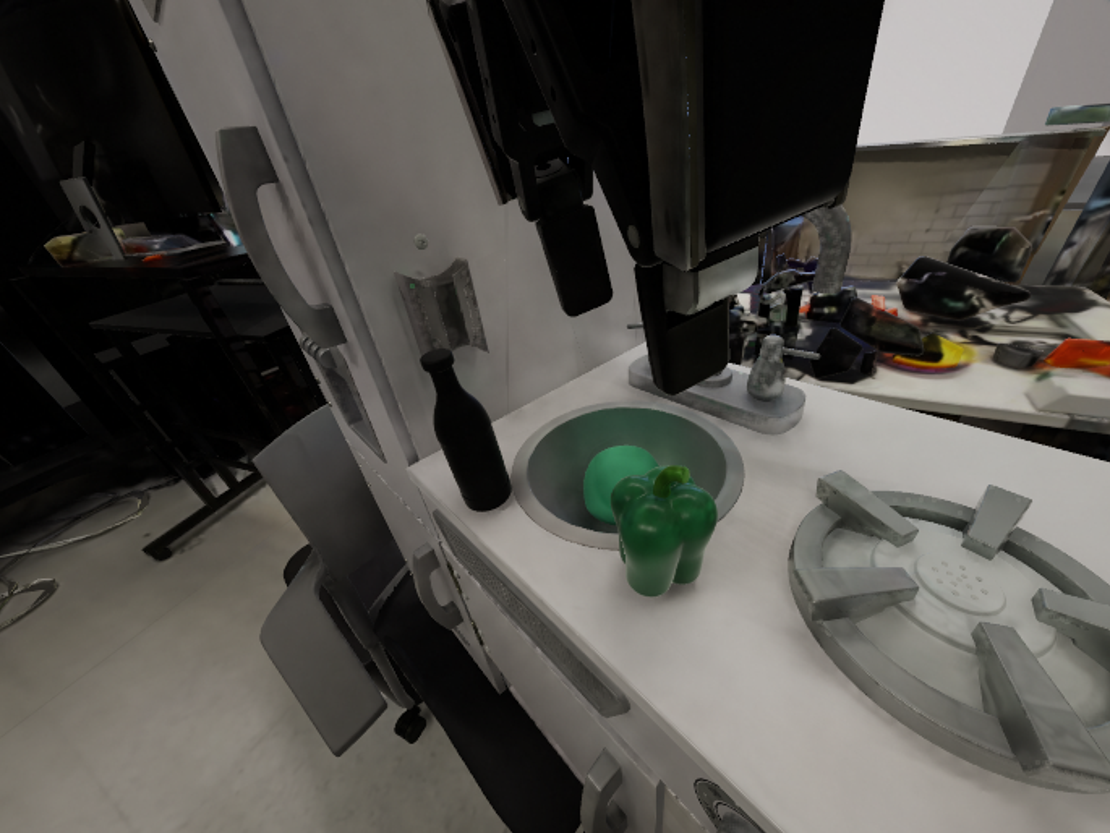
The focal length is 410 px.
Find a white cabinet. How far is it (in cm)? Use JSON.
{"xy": [185, 44], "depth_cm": 24.6}
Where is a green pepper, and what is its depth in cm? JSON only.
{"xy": [676, 506], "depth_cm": 17.8}
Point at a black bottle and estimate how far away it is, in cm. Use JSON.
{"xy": [467, 423], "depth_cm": 22.5}
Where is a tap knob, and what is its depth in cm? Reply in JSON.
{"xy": [759, 383], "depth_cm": 31.1}
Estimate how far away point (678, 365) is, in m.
0.105
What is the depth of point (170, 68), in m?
0.304
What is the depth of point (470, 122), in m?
0.146
